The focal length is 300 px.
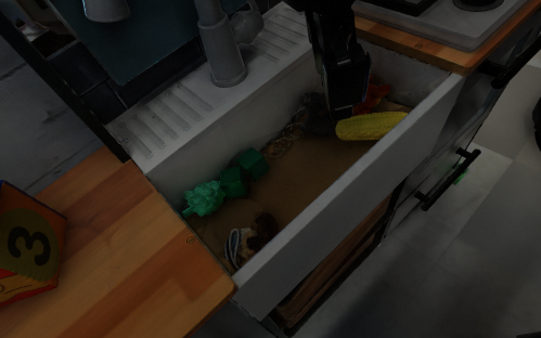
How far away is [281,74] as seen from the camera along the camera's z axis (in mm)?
388

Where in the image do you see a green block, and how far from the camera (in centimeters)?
(232, 185), 38.9 centimeters

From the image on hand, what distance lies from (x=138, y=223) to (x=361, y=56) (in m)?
0.245

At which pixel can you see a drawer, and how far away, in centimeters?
(443,187), 69.4 centimeters

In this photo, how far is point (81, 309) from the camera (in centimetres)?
24.5

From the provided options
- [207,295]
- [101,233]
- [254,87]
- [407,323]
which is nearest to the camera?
[207,295]

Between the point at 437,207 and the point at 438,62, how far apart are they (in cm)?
60.6

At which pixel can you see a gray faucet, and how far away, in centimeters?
(232, 69), 36.8 centimeters

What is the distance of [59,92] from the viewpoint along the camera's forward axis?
25.4cm

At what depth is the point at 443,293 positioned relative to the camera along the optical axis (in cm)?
73.5

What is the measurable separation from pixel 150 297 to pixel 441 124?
0.400 m

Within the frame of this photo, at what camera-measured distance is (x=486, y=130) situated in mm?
975

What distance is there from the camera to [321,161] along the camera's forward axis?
405 mm

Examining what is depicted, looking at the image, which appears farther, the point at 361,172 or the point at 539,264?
the point at 539,264

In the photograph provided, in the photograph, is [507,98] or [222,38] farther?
[507,98]

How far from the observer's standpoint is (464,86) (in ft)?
1.438

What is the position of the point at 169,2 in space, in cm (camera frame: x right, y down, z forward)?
(-10.9, -17.7, 32.0)

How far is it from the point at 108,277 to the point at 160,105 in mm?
222

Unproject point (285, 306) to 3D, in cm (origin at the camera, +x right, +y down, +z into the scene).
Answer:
(2.2, 21.6, 46.9)

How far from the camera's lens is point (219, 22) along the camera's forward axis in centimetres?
32.7
